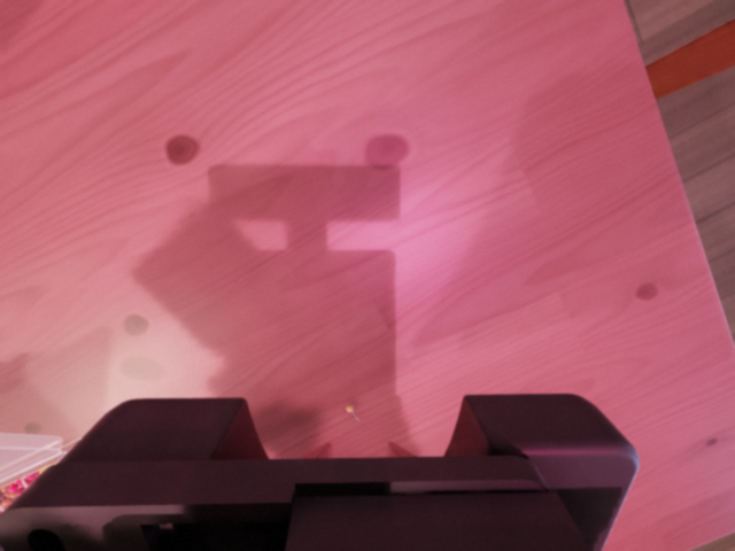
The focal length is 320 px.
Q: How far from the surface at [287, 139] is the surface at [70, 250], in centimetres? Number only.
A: 13.9
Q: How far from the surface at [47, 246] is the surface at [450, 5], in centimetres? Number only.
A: 25.4
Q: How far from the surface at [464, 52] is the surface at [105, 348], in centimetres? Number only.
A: 26.4
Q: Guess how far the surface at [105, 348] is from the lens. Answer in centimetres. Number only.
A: 19.1
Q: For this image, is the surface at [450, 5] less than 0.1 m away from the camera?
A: No
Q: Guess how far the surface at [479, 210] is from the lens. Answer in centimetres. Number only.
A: 18.0
